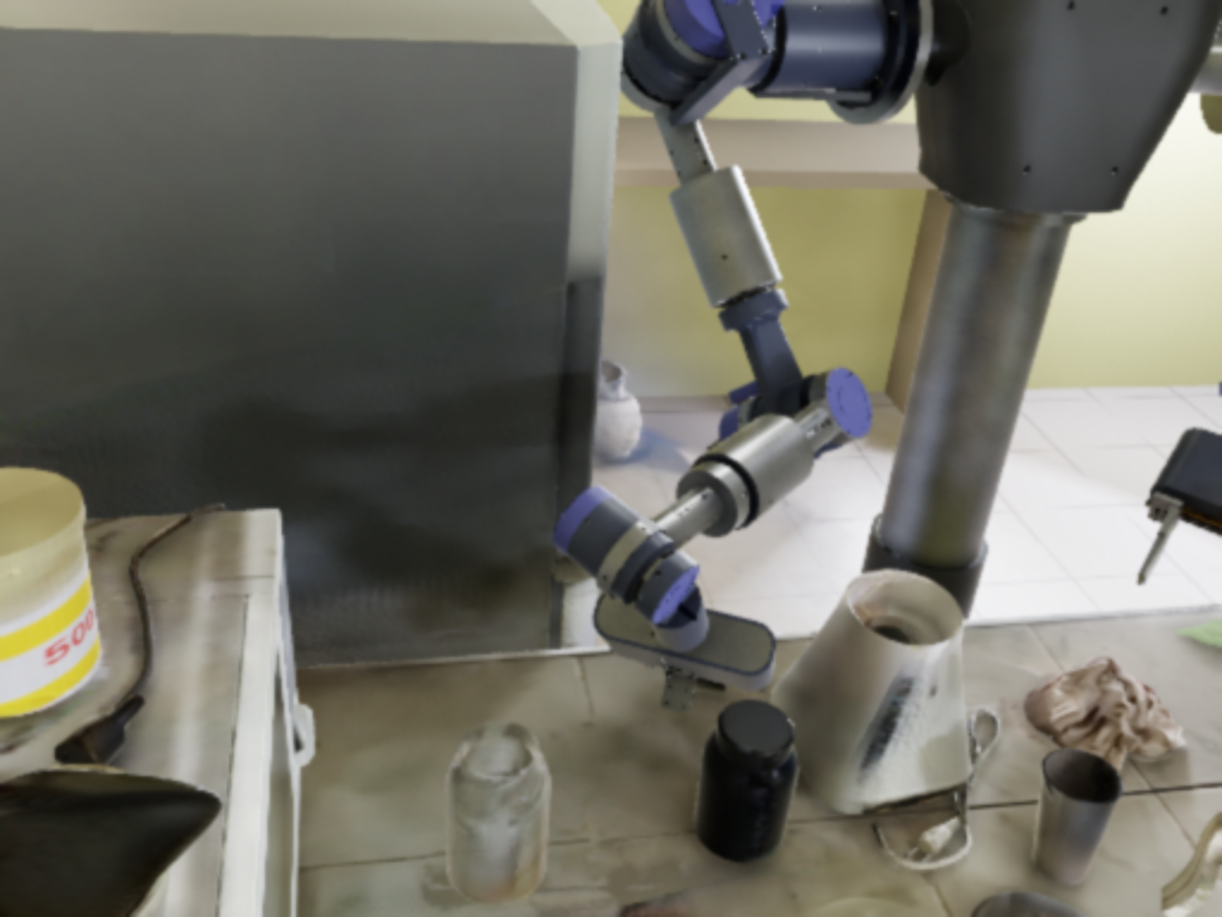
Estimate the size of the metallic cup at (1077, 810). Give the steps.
Real size ≈ 11.4 cm
Edges: (1065, 883), (1087, 752)
Apparent size = √((1087 − 1065)² + (883 − 752)²) = 133 px
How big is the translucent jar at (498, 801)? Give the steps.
Real size ≈ 14.8 cm
Edges: (498, 721), (498, 905)
Apparent size = 905 − 721 = 184 px
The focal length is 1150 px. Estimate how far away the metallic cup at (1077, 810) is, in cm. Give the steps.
Distance from the camera = focal length × real size / apparent size = 1150 × 11.4 / 133 = 98.6 cm
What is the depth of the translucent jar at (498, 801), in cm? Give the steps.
Distance from the camera = focal length × real size / apparent size = 1150 × 14.8 / 184 = 92.5 cm
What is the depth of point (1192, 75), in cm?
120.4
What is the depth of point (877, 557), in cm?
156.4
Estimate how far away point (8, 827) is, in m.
0.572
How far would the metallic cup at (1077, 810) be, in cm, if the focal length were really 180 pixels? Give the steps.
Distance from the camera = focal length × real size / apparent size = 180 × 11.4 / 133 = 15.4 cm
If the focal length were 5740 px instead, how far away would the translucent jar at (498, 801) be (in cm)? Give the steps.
Distance from the camera = focal length × real size / apparent size = 5740 × 14.8 / 184 = 461.7 cm
